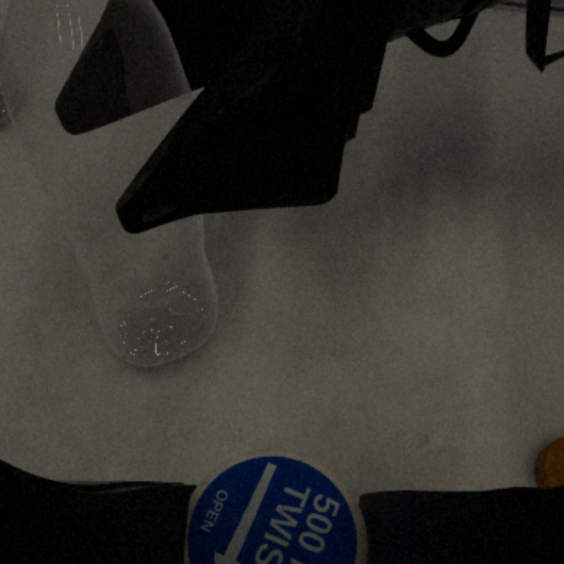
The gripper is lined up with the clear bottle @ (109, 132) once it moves 4.8 centimetres to the left and 3.8 centimetres up.
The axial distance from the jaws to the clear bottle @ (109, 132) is 11.2 centimetres.
